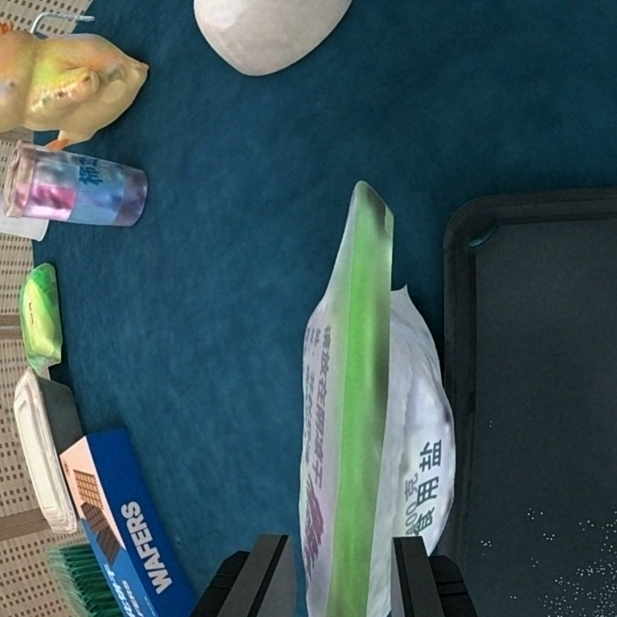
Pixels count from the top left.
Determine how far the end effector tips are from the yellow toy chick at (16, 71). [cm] 39.5
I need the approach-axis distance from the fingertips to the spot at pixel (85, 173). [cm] 17.2
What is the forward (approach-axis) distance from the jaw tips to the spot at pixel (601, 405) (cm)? 7.0
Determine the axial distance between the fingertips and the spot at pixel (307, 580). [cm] 0.9
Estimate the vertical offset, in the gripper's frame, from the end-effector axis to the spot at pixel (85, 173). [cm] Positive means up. 16.0
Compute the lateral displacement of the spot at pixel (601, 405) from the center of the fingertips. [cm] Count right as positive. 10.1
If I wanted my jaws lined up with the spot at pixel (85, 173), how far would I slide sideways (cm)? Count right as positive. -20.2
